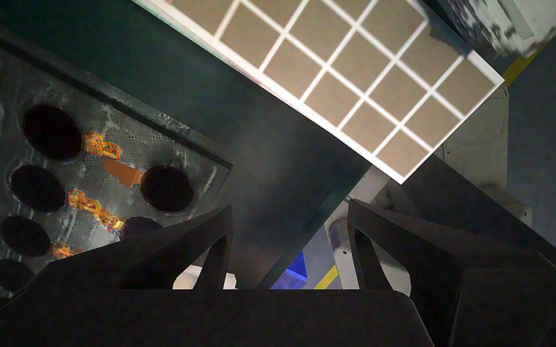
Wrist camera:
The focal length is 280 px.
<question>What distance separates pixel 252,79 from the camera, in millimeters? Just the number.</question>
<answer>187</answer>
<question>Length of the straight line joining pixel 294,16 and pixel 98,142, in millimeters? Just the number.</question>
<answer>164</answer>
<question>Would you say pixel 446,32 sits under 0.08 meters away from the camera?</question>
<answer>Nope</answer>
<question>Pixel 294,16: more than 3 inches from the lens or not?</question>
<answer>Yep</answer>
